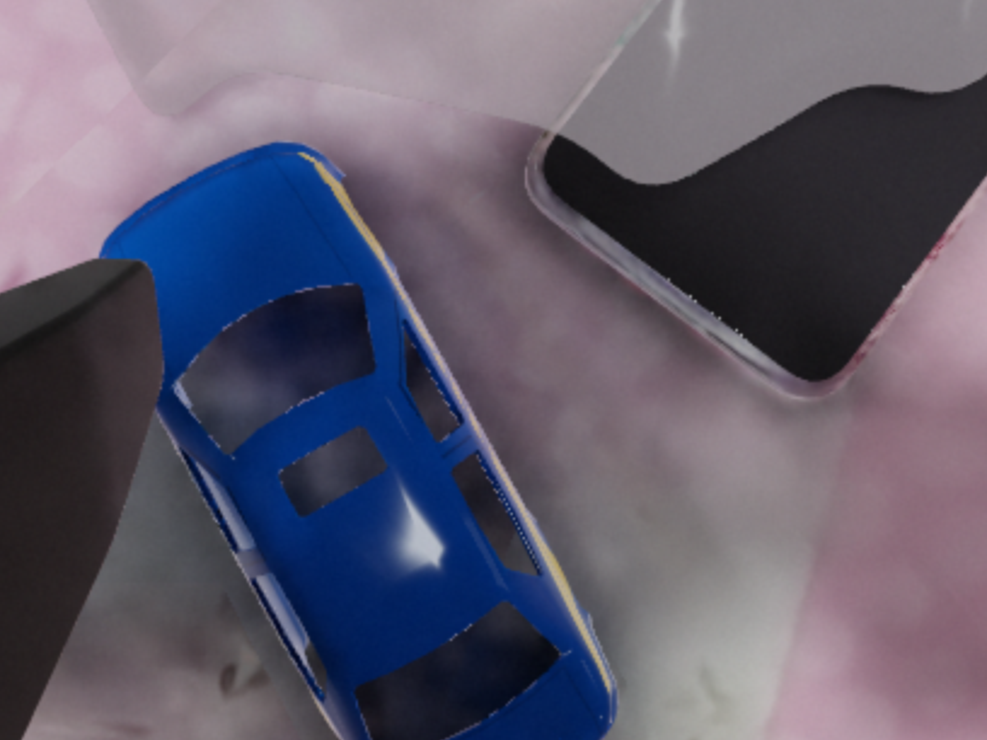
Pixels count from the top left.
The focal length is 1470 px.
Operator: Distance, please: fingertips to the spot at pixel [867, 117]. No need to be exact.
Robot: approximately 18 cm
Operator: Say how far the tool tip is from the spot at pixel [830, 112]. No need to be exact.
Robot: approximately 18 cm
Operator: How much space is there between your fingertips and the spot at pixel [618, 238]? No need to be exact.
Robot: approximately 17 cm
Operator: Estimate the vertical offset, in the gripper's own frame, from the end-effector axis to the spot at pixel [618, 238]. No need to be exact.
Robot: 6 cm down
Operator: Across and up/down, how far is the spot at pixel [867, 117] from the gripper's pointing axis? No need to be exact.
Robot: 4 cm right / 4 cm down
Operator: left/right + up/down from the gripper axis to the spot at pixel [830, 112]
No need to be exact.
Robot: 3 cm right / 4 cm down
